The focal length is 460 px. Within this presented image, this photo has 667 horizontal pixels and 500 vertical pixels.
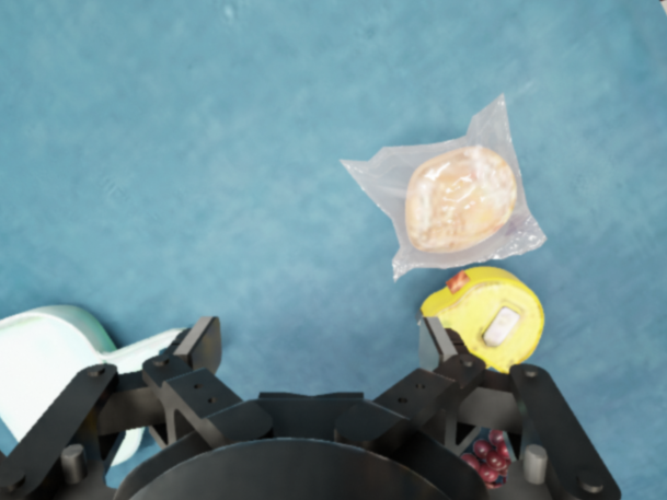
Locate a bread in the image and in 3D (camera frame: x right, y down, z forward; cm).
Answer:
(478,195), at (9.2, -3.5, 29.1)

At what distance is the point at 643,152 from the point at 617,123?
0.030 metres

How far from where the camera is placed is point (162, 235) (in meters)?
0.345

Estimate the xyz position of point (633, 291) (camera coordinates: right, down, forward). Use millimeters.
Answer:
(230, 32, 348)

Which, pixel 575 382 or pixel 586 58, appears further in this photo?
pixel 575 382

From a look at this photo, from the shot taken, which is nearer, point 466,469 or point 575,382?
point 466,469

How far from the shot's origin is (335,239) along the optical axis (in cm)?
34.3

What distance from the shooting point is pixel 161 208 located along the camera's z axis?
1.115ft

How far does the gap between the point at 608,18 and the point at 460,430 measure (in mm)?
297

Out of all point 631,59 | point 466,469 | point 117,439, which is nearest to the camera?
point 466,469

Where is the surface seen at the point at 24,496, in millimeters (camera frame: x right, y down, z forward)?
(-64, 51, 96)

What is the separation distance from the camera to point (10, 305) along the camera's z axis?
14.29 inches

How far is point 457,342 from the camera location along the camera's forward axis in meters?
0.175

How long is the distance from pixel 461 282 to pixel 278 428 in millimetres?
230

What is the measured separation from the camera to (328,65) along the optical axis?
311mm

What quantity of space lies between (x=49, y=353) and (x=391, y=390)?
34.9 cm

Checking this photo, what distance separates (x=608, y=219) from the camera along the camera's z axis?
0.334 m

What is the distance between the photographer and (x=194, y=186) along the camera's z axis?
0.335 meters
